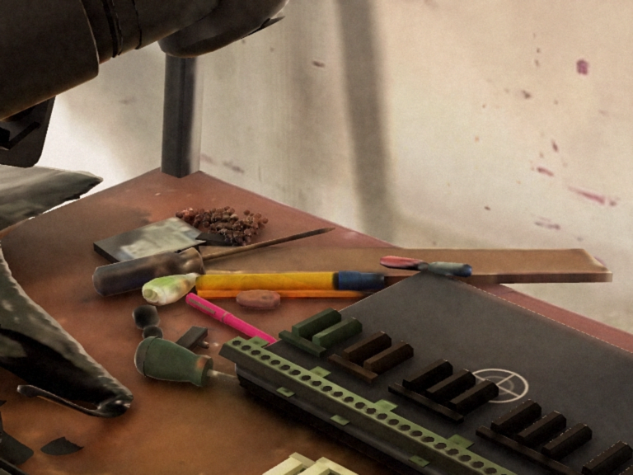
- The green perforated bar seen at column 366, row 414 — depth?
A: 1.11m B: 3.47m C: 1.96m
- A: 1.11m
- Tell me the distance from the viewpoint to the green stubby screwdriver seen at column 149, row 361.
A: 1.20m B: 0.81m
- A: 1.20m
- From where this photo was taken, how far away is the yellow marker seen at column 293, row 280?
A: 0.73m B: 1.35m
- B: 1.35m
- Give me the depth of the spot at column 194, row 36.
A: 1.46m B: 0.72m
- B: 0.72m
